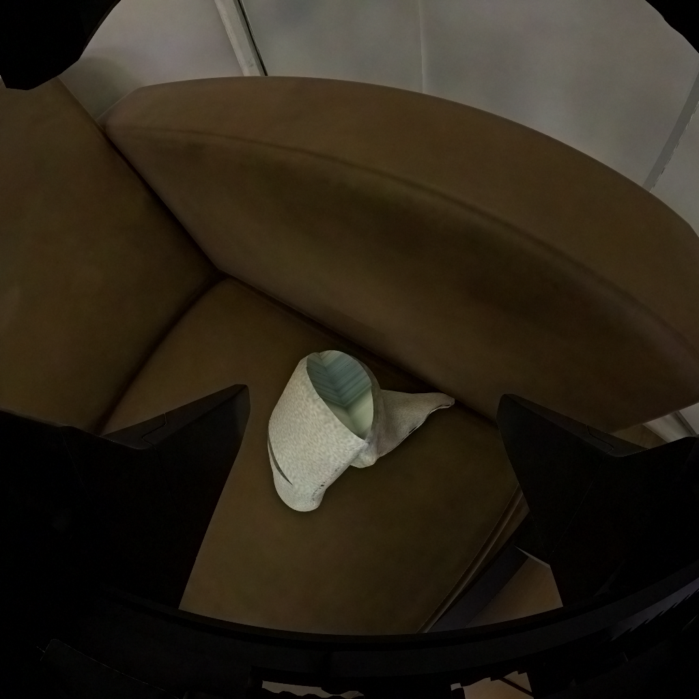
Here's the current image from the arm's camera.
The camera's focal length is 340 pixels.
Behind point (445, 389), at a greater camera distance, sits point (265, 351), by 56 mm.
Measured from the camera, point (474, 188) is 132 mm away.
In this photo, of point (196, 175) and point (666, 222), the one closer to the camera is point (666, 222).
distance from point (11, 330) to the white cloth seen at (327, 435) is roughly 381 mm
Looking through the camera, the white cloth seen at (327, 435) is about 228 mm away.
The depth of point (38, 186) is 224 mm.
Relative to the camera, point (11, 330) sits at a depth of 249 mm.
